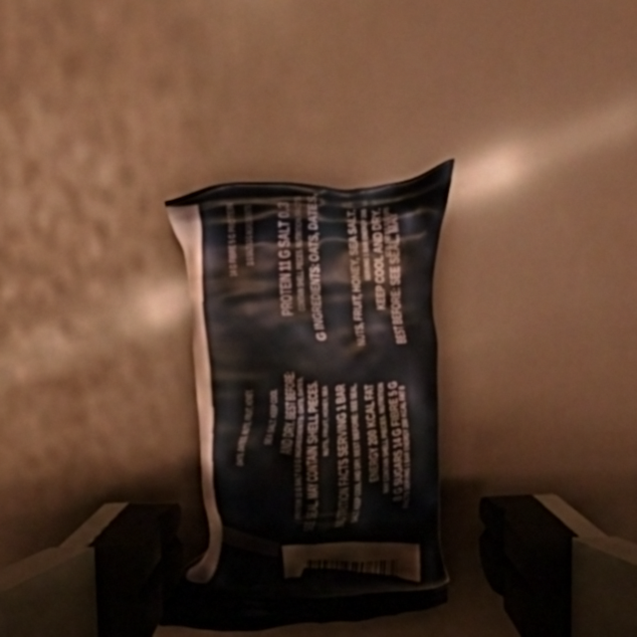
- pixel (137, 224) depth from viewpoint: 3.8 inches.
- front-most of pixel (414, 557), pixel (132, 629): Pixel (132, 629).
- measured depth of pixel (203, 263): 3.3 inches.
